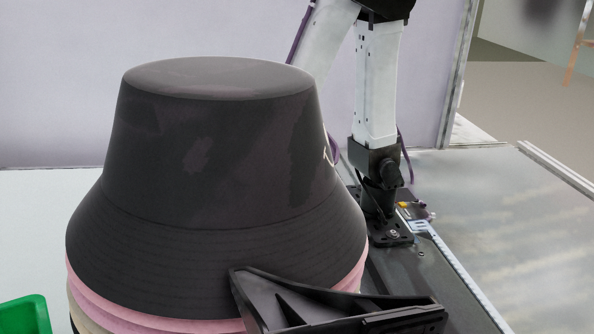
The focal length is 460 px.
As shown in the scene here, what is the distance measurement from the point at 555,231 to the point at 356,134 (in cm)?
40.3

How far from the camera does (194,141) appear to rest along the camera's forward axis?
0.930ft

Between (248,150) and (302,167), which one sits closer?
(248,150)

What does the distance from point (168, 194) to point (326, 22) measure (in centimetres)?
40.3

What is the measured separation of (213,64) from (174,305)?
18.5 cm

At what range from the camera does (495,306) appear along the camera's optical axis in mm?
633

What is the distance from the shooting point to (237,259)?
29.1 centimetres

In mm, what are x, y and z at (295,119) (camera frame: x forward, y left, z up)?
(308, 1, 31)

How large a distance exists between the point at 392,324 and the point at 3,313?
0.468 meters

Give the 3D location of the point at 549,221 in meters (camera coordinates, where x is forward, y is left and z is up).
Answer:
(0.848, -0.462, -0.101)

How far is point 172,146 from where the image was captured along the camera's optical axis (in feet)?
0.937

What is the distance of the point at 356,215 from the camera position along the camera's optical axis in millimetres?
376

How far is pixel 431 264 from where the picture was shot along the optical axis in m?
0.708

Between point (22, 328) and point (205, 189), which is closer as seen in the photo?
point (205, 189)

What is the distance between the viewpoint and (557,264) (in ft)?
2.392

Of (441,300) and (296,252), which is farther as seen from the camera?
(441,300)

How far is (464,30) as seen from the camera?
103.4cm
